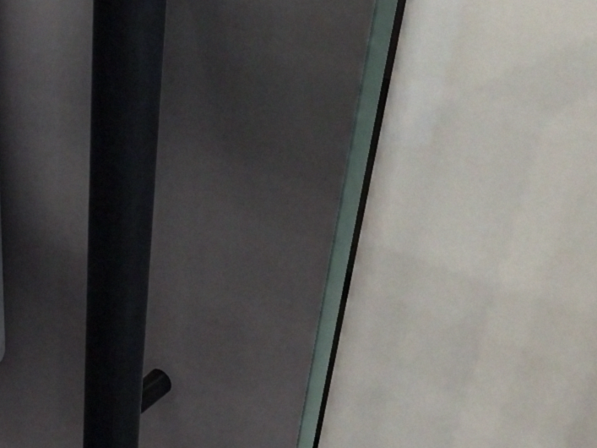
What's the distance from my viewpoint to the point at (x=321, y=144)?
6.8 inches
What's the distance from my viewpoint to the point at (x=161, y=349)?
8.7 inches
What's the distance from my viewpoint to the point at (x=111, y=382)?
7.7 inches
What's the distance from my viewpoint to the point at (x=457, y=382)?
7.8 inches
What's the distance from my viewpoint to the point at (x=179, y=409)?
8.9 inches
What's the distance from my viewpoint to the point at (x=239, y=179)?
7.4 inches
The point at (x=111, y=382) to the point at (x=555, y=49), how far?
5.0 inches
I'm checking: the point at (x=555, y=49) further than 10 inches from the camera? True or false?
false
